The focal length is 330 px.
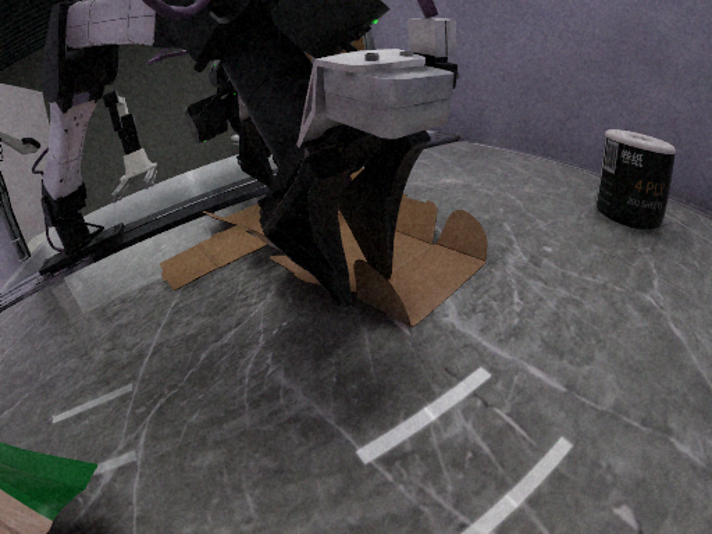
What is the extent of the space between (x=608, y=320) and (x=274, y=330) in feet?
0.852

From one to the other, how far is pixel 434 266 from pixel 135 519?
0.297m

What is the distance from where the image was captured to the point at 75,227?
1.448 ft

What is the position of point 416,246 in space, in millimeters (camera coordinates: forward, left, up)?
(324, -60, 20)

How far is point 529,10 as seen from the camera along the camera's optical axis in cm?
44.1

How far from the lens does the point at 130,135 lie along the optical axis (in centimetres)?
102.3

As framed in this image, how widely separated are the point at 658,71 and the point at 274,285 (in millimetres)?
650

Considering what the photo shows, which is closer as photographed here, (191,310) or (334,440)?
(334,440)

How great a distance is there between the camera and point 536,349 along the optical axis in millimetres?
191

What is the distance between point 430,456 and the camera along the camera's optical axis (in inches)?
5.73

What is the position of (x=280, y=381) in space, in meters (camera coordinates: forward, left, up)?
(0.203, 0.050, -0.075)

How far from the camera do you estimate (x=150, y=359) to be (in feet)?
0.761

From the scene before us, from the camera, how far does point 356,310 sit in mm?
256

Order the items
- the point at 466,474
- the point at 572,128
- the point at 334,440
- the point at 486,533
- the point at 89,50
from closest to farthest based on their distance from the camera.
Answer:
the point at 486,533, the point at 466,474, the point at 334,440, the point at 89,50, the point at 572,128

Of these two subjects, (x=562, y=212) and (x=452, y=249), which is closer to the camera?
(x=452, y=249)

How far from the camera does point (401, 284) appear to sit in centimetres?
27.5

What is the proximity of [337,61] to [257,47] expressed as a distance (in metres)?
0.110

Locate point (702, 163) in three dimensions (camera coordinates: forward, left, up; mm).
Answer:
(293, -551, 165)

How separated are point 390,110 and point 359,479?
0.539 feet

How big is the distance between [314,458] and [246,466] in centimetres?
3.9

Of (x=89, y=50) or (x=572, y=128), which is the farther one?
(x=572, y=128)

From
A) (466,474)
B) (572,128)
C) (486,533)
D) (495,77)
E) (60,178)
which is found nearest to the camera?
(486,533)

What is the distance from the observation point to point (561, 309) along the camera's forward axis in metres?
0.217
